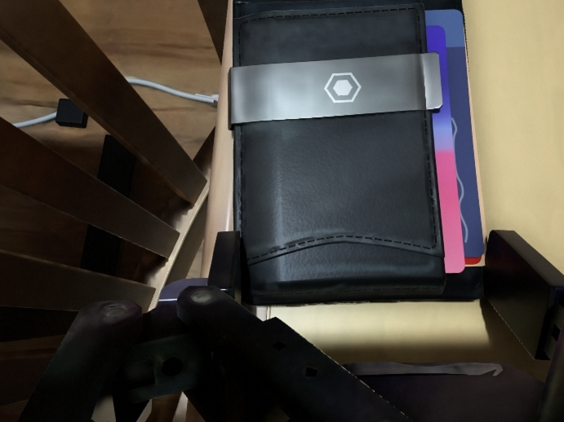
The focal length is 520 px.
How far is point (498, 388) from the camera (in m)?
0.09
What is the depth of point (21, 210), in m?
0.97
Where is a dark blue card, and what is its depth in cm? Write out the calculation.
Location: (455, 52)
Endpoints: (443, 9), (470, 258)
Span in the image = sqrt((470 - 443)^2 + (258 - 9)^2) = 250 px
Physical span ≈ 8.5 cm
Depth = focal length * physical span / span in the image = 520 * 8.5 / 250 = 17.7 cm
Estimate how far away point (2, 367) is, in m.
0.22
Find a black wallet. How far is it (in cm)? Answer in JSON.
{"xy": [322, 94], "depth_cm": 17.0}
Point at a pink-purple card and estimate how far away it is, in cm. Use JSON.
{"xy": [449, 167], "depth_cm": 16.6}
